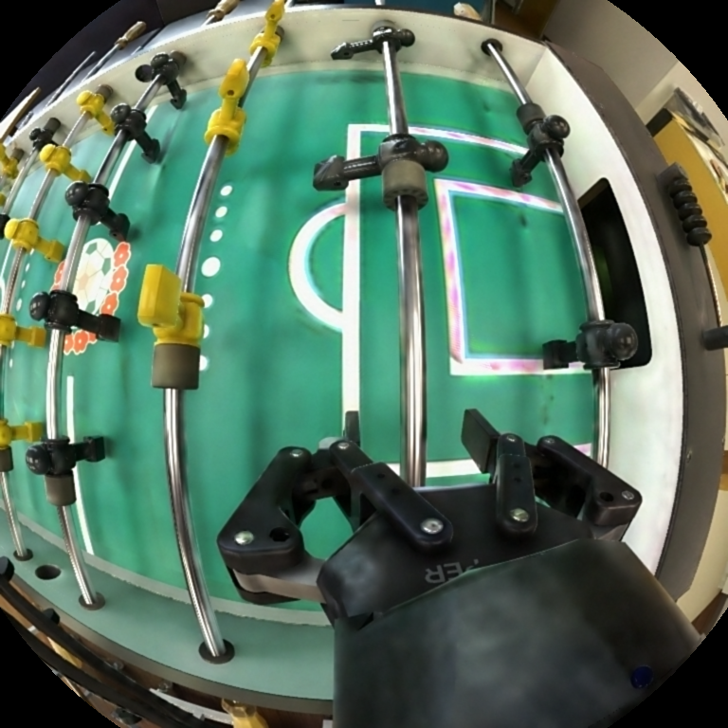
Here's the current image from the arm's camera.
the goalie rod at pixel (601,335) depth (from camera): 0.16 m
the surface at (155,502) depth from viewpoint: 0.23 m
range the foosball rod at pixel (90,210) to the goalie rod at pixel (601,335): 0.44 m
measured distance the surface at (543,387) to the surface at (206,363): 0.31 m
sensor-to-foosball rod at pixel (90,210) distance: 0.17 m
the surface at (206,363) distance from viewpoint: 0.24 m
